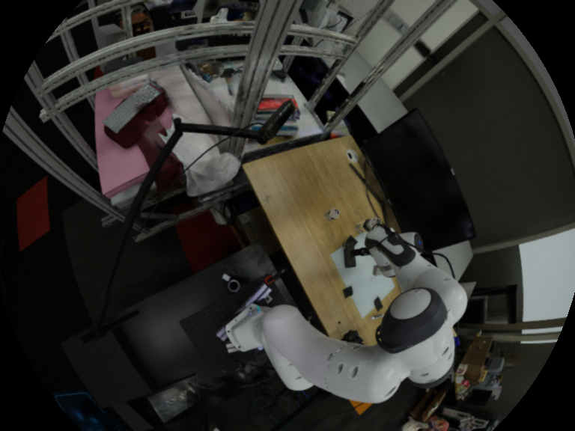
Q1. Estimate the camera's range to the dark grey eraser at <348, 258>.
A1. 95.0 cm

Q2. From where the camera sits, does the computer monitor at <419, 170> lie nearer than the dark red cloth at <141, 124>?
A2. No

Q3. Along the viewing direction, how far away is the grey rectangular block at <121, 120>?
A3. 60.0 cm

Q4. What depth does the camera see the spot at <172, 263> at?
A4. 134.6 cm

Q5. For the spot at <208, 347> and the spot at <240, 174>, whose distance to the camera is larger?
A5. The spot at <240, 174>

